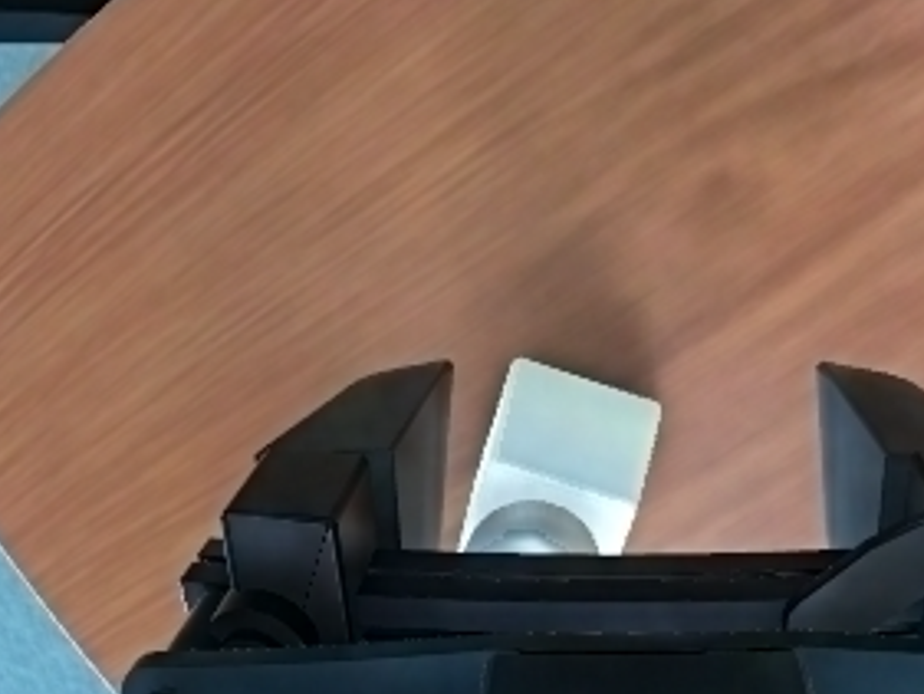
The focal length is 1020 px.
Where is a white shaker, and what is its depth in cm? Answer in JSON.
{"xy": [586, 475], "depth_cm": 18.8}
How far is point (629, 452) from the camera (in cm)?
20.4
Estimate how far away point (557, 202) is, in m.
0.23
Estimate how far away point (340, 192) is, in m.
0.23
